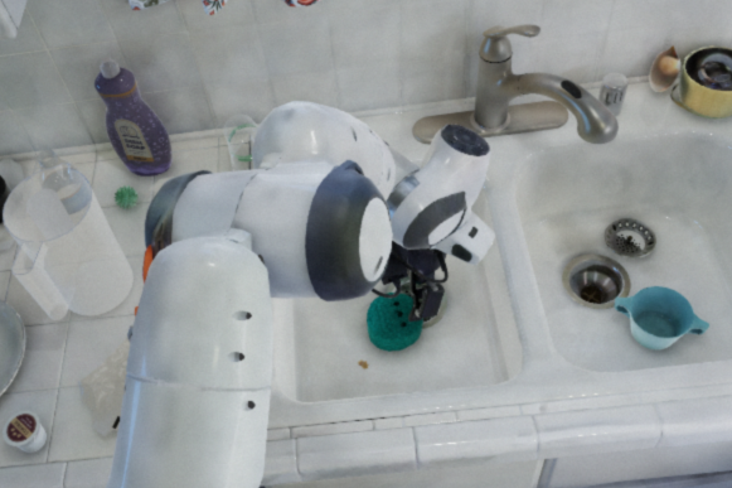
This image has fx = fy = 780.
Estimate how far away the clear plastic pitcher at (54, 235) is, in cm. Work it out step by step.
Physical size ≈ 22.8 cm
Endpoints: (26, 177), (93, 315)
Size in the image = √((93 - 26)² + (315 - 177)²) = 153 px
Distance from the camera = focal length · physical size / size in the image = 780 · 22.8 / 153 = 116.2 cm
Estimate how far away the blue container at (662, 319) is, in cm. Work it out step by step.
Physical size ≈ 9.8 cm
Endpoints: (650, 286), (672, 344)
Size in the image = √((672 - 650)² + (344 - 286)²) = 62 px
Distance from the camera = focal length · physical size / size in the image = 780 · 9.8 / 62 = 123.3 cm
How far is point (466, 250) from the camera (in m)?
1.105
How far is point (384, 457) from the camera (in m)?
1.019
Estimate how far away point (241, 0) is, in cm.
118.9
